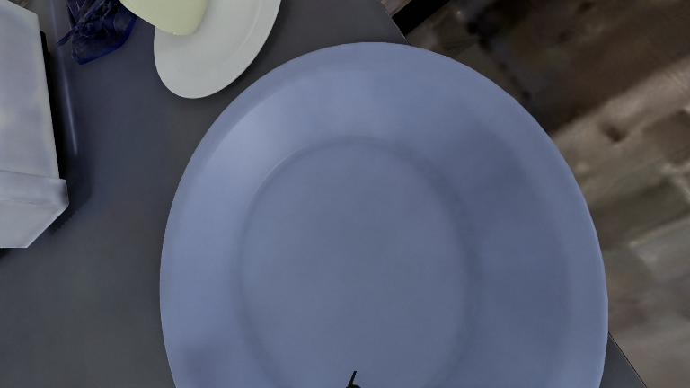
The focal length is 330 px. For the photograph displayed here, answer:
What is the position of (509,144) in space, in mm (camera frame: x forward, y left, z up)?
(150, -74, 22)

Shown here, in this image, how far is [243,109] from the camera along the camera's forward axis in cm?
23.2

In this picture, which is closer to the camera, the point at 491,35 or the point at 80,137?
the point at 80,137

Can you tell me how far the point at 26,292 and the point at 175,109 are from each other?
1.033ft

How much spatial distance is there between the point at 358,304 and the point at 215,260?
11.7cm

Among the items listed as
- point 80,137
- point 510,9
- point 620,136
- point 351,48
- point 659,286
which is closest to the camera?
point 351,48

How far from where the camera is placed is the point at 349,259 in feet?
0.679

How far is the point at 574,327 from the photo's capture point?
0.129 m

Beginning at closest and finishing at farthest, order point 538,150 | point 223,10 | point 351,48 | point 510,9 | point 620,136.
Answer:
point 538,150
point 351,48
point 223,10
point 620,136
point 510,9

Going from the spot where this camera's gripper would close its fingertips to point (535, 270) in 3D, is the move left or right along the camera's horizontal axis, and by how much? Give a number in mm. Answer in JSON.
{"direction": "right", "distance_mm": 87}

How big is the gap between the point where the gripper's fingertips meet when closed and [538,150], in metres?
0.127

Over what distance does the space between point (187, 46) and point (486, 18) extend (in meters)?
0.937

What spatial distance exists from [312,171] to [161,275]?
137 mm

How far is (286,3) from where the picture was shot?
0.877 ft

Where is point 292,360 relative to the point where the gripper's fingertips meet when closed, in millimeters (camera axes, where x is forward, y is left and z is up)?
(125, 30, -51)

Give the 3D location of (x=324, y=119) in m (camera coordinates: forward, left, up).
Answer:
(0.220, 0.013, 0.049)

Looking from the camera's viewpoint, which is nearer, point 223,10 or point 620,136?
point 223,10

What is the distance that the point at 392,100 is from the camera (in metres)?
0.190

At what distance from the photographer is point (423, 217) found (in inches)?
7.44

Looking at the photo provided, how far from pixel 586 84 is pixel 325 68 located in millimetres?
896

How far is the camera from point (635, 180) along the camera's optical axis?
2.486 feet

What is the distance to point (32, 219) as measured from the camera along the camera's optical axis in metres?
0.340

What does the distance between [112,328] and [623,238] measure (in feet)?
3.143

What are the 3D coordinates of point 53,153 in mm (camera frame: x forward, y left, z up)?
(363, 318, 45)

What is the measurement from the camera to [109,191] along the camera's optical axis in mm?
350

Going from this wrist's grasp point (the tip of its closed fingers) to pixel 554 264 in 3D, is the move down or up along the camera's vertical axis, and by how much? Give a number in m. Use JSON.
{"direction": "up", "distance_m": 0.028}

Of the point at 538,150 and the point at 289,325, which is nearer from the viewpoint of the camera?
the point at 538,150
